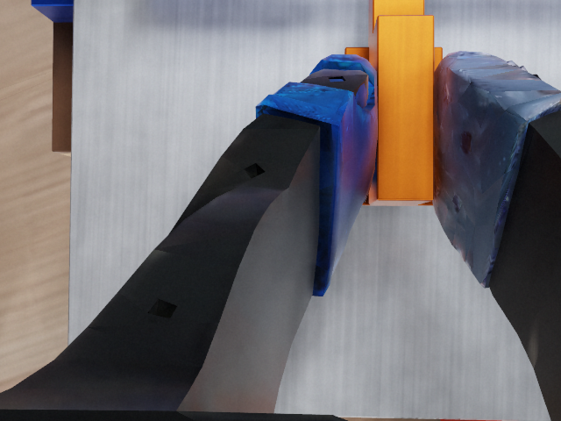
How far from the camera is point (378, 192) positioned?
108mm

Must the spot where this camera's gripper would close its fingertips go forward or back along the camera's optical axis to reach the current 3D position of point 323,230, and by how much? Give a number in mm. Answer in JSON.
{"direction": "back", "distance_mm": 22}

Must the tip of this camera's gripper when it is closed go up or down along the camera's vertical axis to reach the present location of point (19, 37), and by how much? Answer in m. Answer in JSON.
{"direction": "up", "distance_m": 0.040}

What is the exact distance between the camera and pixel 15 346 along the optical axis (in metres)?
0.285

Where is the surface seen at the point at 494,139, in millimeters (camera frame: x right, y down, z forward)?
(26, -9, 94)

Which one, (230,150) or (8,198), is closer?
(230,150)

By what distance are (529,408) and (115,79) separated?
10.0 centimetres

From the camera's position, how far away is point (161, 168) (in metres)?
0.150

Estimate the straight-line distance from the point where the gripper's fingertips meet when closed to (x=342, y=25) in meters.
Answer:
0.030

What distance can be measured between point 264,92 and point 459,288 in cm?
5.2

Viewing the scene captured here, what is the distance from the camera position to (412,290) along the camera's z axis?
146 millimetres

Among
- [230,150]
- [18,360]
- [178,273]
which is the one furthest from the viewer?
[18,360]

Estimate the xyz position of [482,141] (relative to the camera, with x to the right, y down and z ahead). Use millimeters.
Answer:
(25, -9, 96)

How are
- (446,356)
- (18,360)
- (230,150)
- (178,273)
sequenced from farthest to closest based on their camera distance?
(18,360) → (446,356) → (230,150) → (178,273)

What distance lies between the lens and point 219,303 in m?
0.060

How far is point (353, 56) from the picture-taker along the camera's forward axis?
0.107m

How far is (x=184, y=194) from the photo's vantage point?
0.491 feet

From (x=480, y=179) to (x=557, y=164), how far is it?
0.016 metres

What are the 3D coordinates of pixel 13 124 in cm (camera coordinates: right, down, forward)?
(-9.7, -3.1, 28.7)

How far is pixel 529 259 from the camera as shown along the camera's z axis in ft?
0.311

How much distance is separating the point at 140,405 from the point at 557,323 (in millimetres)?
59

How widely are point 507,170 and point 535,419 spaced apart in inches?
2.77

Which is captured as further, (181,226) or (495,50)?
(495,50)

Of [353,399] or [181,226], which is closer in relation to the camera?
[181,226]

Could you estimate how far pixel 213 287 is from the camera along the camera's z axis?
6.2 cm

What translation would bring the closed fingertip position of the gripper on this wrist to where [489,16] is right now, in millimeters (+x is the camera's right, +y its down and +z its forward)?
(21, -13, 25)

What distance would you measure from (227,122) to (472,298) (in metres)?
0.057
